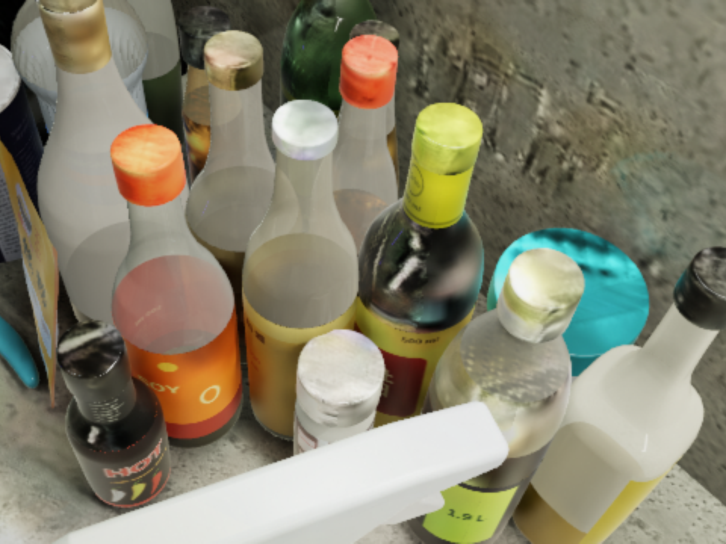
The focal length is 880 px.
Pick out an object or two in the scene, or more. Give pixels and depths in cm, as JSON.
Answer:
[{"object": "clear bottle", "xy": [309, 304], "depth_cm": 44.5}, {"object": "small dark bottle", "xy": [102, 440], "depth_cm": 46.5}]

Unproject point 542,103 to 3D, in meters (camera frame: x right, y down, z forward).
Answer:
(0.101, -0.095, 0.498)

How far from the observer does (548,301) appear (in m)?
0.348

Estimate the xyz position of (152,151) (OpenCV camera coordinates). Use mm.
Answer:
(-91, -52, 383)

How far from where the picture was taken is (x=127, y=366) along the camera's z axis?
0.437 metres

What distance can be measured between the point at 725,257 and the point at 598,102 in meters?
0.145

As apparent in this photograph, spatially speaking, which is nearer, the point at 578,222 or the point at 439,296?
the point at 439,296

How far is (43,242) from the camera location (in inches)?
18.85

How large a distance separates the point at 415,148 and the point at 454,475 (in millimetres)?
167

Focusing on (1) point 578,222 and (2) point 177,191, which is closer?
(2) point 177,191

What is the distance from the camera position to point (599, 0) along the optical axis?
43.0cm

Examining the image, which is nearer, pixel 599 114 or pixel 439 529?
pixel 599 114

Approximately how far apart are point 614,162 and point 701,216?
0.180 feet

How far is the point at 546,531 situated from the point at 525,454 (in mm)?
117

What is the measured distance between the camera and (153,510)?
25.4 centimetres

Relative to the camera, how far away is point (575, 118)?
1.590 ft

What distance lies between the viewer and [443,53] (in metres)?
0.540

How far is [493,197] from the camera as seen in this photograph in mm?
579
